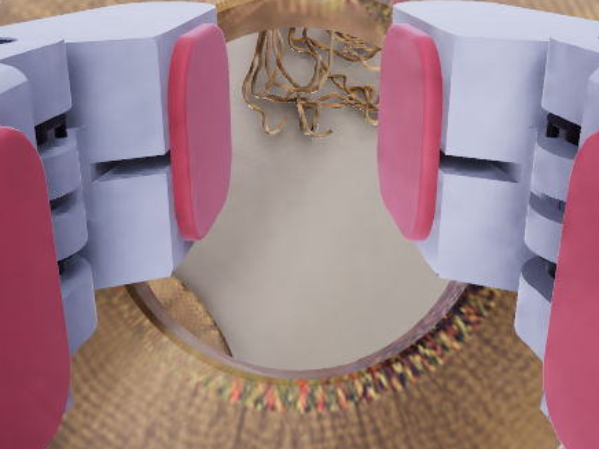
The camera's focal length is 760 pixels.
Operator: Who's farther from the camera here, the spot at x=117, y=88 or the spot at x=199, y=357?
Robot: The spot at x=199, y=357, I'd say.
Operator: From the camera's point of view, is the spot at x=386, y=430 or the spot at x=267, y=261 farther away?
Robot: The more distant is the spot at x=267, y=261.
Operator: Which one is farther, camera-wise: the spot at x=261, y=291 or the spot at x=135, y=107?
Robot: The farther one is the spot at x=261, y=291.
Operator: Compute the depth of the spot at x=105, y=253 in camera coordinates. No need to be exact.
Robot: About 4 in from the camera.
